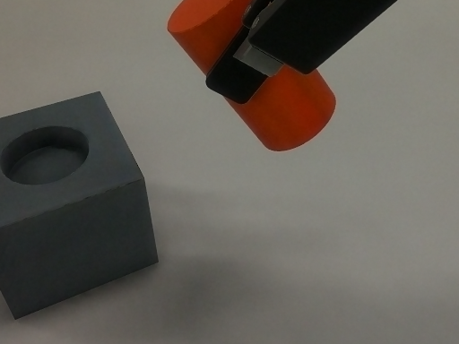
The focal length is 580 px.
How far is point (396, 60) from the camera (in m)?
0.561
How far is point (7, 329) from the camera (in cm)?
33.6
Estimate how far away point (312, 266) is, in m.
0.377
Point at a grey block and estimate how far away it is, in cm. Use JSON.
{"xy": [63, 184], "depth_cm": 31.8}
